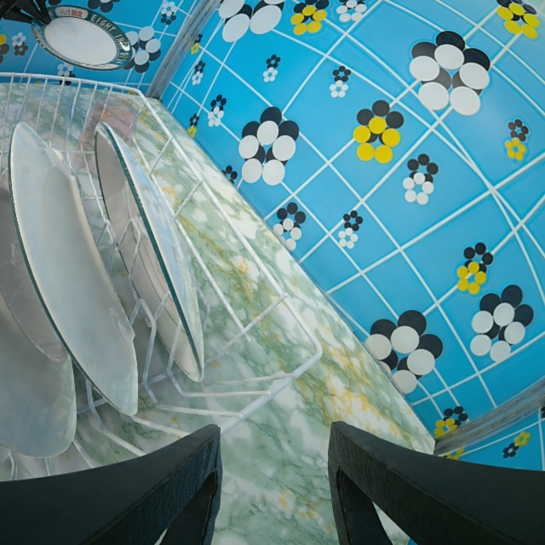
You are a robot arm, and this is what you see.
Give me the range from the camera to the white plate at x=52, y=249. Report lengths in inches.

Around 3.1 in.

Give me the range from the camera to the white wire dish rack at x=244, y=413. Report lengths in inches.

Around 5.4 in.

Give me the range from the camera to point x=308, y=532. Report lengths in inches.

Around 7.7 in.

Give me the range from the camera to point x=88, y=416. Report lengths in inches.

Around 6.7 in.

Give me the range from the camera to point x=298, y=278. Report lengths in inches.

Around 19.1 in.

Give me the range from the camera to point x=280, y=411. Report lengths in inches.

Around 11.3 in.

